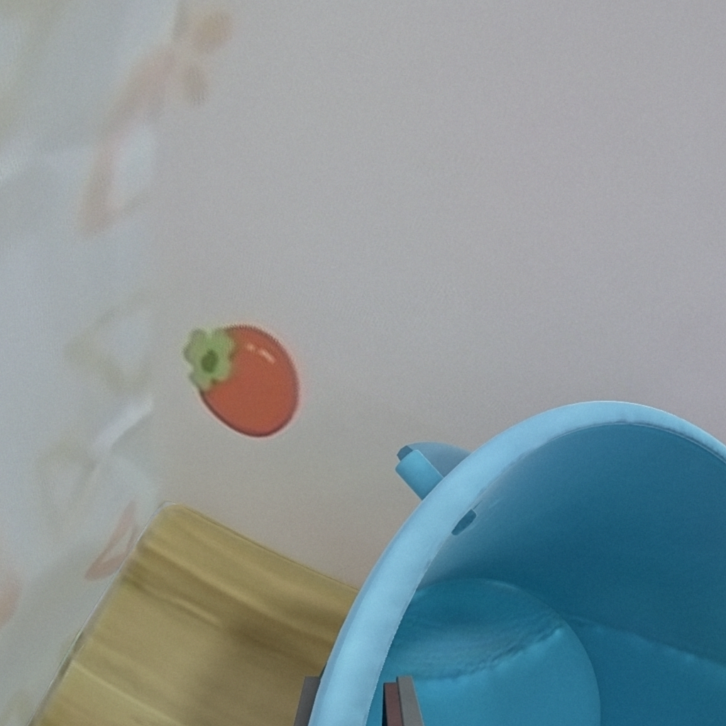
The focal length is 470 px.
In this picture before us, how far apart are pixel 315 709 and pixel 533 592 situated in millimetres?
191

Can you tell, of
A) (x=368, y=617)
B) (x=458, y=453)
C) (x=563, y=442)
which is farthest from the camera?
(x=458, y=453)

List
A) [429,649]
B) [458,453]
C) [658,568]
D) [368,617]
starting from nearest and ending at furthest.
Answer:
[368,617]
[458,453]
[658,568]
[429,649]

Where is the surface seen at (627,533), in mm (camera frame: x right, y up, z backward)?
(114, -71, -168)

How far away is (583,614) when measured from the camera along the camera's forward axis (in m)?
0.202

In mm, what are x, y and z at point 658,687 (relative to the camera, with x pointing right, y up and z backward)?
(147, -157, -157)

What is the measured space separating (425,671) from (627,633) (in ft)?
0.347

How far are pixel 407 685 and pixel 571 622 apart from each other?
0.578 ft

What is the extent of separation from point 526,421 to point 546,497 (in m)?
0.058

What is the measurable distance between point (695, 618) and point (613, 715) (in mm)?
76

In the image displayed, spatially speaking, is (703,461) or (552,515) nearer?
(703,461)

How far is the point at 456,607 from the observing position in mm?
206

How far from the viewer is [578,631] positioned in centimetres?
20.6

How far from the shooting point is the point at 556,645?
0.203m

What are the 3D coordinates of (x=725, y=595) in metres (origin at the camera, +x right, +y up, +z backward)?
(0.157, -0.097, -0.140)

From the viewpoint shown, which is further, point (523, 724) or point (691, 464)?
point (523, 724)

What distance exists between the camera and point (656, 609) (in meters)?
0.168

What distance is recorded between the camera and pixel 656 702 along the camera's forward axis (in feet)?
0.503

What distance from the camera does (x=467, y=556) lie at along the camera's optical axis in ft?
0.605

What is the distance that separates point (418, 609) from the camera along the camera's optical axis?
0.660 ft

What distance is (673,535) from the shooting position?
0.156m

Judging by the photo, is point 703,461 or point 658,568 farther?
point 658,568

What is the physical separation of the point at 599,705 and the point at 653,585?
8.5 centimetres
